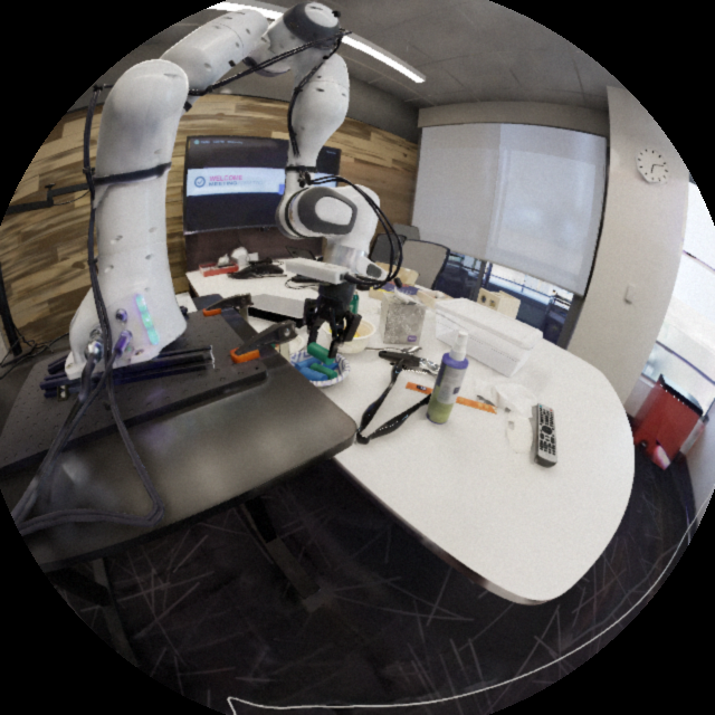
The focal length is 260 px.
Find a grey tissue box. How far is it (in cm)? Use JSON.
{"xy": [394, 330], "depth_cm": 76.5}
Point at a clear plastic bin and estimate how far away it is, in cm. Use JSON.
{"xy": [508, 356], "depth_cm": 64.5}
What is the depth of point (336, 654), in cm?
46.6
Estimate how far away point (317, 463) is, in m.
0.241
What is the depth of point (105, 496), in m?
0.137
